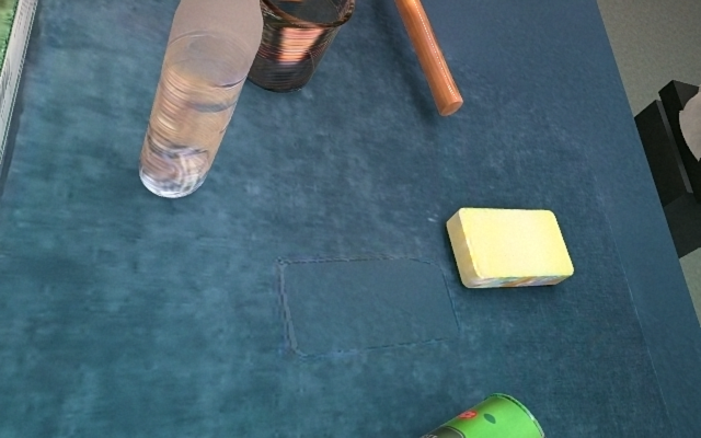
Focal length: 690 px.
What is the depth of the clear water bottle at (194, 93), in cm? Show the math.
Physical span ~ 5.3 cm
Opposite edges: (157, 85), (236, 104)
Span in pixels = sqrt((236 - 157)**2 + (104 - 85)**2) = 81 px
Depth = focal length * physical span / span in pixels = 690 * 5.3 / 81 = 45.1 cm
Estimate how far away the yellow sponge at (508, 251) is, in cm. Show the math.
Physical span ~ 7.4 cm
Opposite edges: (507, 209), (510, 287)
Span in pixels = sqrt((510 - 507)**2 + (287 - 209)**2) = 78 px
Depth = focal length * physical span / span in pixels = 690 * 7.4 / 78 = 65.5 cm
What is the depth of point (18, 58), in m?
0.522
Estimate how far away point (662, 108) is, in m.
0.882
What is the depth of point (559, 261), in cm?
64.4
